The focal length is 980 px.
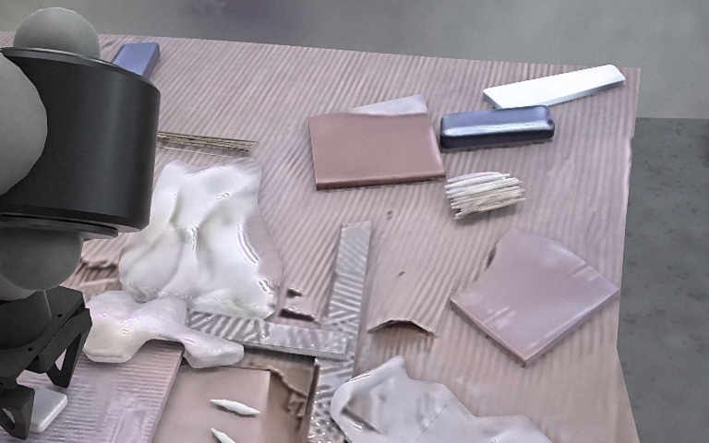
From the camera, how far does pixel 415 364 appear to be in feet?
3.021

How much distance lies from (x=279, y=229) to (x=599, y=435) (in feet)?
1.387

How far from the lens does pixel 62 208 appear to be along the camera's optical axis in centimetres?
37.2

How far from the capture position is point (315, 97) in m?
1.339

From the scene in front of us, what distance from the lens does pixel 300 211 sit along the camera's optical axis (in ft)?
3.659

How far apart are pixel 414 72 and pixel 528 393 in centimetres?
64.2

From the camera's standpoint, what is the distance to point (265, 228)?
3.526 ft

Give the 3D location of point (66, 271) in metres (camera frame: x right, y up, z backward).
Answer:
(-0.118, -0.021, -0.403)

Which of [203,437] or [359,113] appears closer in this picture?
[203,437]

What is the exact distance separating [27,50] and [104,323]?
21.38 inches

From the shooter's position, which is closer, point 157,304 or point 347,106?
point 157,304

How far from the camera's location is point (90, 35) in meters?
0.410

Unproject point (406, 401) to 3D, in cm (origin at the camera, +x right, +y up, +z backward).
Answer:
(4.6, -15.8, -86.7)

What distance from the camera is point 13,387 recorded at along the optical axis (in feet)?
2.423

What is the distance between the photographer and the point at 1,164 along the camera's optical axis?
35.9 centimetres

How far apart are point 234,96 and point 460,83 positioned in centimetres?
31.4

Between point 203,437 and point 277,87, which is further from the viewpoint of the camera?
point 277,87
